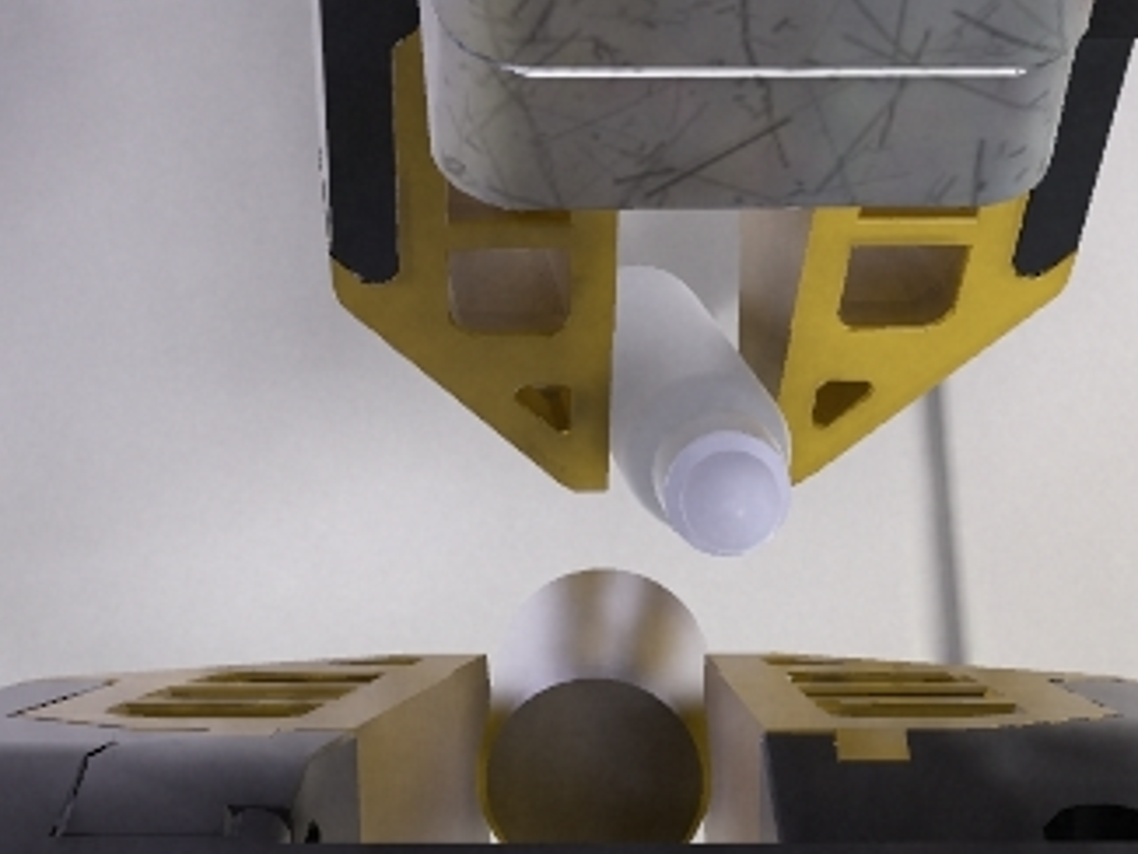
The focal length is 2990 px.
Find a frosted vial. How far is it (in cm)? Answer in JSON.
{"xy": [684, 344], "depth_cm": 28.1}
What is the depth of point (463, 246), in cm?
26.3
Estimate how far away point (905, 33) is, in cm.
18.2
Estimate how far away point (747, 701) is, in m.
0.17
